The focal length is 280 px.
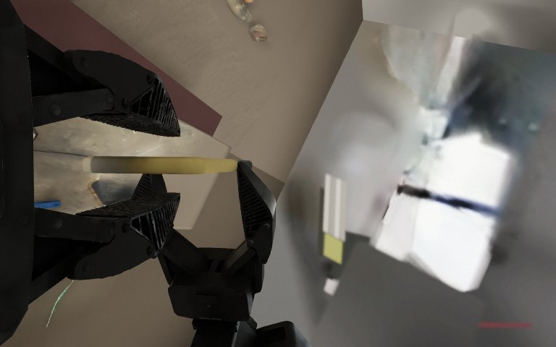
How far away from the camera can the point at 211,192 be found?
205.5 cm

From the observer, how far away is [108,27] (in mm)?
1044

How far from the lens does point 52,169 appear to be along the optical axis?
1.465ft

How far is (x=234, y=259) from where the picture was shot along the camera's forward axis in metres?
0.27

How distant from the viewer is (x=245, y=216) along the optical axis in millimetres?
238

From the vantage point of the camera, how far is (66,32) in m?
0.78

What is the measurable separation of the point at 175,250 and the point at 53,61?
215 millimetres

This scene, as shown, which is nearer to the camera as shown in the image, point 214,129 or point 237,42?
point 214,129

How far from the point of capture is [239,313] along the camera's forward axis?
275mm

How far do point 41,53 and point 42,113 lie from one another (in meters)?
0.02

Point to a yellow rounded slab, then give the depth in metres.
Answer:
[90, 163], 0.154 metres

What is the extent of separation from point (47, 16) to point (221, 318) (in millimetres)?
903

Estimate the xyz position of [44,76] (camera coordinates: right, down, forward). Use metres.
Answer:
(-0.078, -0.032, 0.093)

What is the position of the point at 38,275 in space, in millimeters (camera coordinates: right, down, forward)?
(-76, 32, 89)

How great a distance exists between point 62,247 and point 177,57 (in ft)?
4.73

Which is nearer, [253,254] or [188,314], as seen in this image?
[253,254]

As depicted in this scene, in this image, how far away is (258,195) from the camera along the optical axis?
0.23 meters

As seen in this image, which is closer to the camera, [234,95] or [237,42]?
[237,42]
